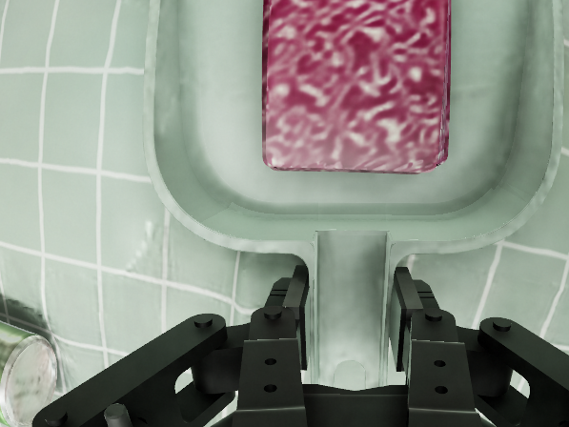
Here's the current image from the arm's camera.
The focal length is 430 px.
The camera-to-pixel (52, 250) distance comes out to 0.207 m.
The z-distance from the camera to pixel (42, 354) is 0.211 m.
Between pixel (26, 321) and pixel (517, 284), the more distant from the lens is pixel (26, 321).
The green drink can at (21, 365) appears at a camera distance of 0.191 m.
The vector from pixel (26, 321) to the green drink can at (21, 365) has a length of 0.038 m.
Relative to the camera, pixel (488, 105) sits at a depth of 0.141 m.
